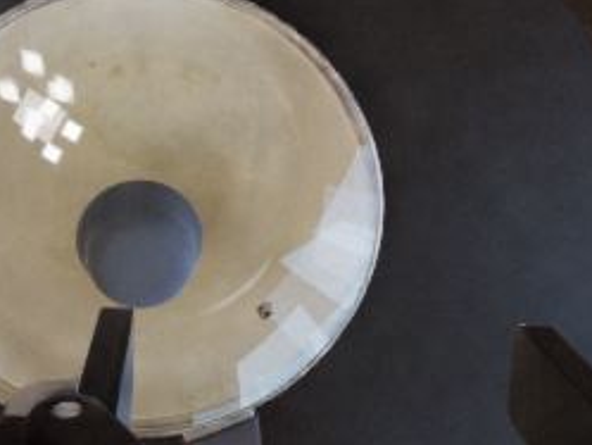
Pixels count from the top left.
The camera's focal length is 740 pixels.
[request] Looking at this photo, what's the depth of the clear pan lid at (222,120)?
a: 36.9 cm
b: 22.0 cm
c: 13.1 cm
d: 61.8 cm
[reply] a
[request] Looking at this photo, what's the depth of the surface at (386,348)?
a: 55.3 cm
b: 36.4 cm
c: 23.9 cm
d: 84.1 cm
[reply] a
[request] Looking at this photo, what's the depth of the surface at (331,29)?
a: 21.2 cm
b: 45.5 cm
c: 97.7 cm
[reply] b
